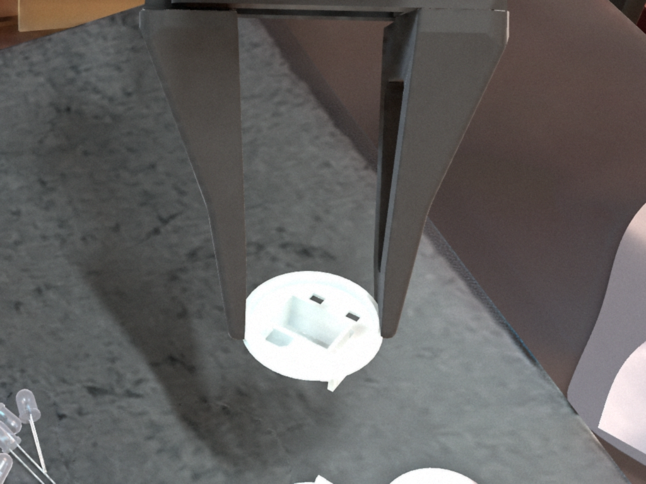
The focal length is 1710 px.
(1) Pixel (58, 145) to the white plastic cap at (280, 305), how far? Reply in plain English.
Solution: approx 14.0 cm
(2) dist pixel (452, 220) to pixel (531, 236)? Reply in plain English.
Solution: Best guess: 2.6 cm.
(3) distance from camera to the white plastic cap at (280, 305)? Reply in plain English.
Solution: Estimated at 40.1 cm.
(4) How much distance separates the camera from pixel (58, 145)? Reply in plain English.
Solution: 51.4 cm from the camera.
(5) Does pixel (100, 465) fall at a range of less than 90 cm from the camera?
Solution: yes
(6) Pixel (354, 438) is it farther from camera than pixel (531, 236)?
Solution: no
